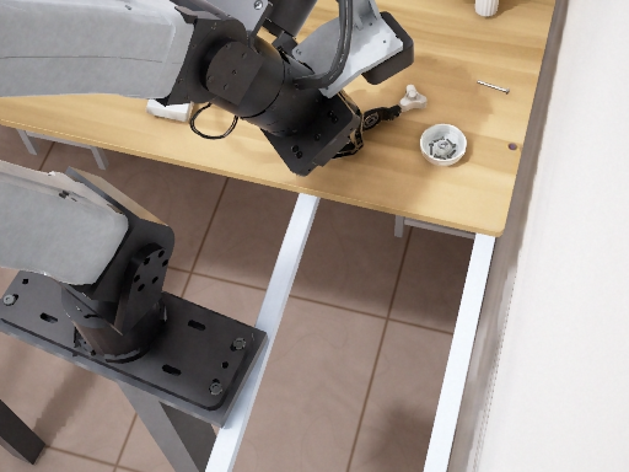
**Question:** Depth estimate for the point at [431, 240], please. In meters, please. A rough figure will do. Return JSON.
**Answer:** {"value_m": 1.8}

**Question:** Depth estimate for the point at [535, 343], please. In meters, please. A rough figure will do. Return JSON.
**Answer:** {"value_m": 0.4}

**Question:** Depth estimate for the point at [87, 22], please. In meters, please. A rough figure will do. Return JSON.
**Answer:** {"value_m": 0.5}

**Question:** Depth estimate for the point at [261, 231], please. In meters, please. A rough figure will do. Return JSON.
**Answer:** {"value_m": 1.8}

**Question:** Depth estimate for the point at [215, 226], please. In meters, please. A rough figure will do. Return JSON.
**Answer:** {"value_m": 1.8}

